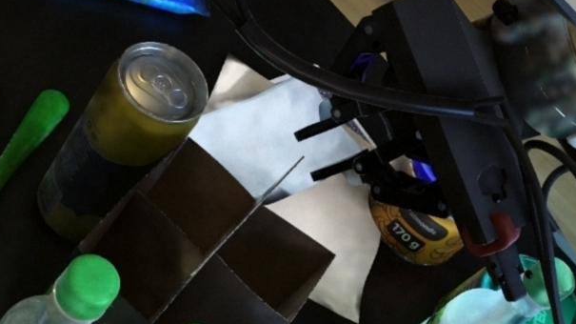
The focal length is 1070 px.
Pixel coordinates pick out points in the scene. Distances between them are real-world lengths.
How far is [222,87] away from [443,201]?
0.225m

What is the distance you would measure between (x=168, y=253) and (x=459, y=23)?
203 mm

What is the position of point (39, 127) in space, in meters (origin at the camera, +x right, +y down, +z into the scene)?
(-0.164, -0.023, 0.704)

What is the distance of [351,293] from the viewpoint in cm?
76.7

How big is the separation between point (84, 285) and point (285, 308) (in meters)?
0.194

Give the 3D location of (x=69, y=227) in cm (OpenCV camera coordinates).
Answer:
(-13.5, 4.0, 66.0)

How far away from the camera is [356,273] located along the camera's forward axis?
779 millimetres

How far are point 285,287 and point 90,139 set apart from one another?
5.99 inches

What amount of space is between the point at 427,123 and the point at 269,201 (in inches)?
8.73

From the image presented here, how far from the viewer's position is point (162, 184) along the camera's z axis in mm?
657

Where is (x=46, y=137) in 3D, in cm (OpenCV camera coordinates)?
(-16.1, -1.6, 70.9)

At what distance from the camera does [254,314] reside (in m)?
0.596

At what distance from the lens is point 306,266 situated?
2.108 feet

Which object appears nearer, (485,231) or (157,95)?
(485,231)

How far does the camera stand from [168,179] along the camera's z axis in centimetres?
65.2

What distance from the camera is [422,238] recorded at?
31.22 inches

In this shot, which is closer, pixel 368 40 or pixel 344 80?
pixel 344 80

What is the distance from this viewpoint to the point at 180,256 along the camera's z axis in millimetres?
597

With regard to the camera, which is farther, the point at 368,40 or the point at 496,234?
the point at 368,40

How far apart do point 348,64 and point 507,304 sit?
0.177m

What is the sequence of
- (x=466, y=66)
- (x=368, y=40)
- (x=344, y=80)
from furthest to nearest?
(x=368, y=40) > (x=466, y=66) > (x=344, y=80)

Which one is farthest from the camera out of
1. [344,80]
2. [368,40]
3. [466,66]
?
[368,40]

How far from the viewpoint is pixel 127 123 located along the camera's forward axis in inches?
22.87
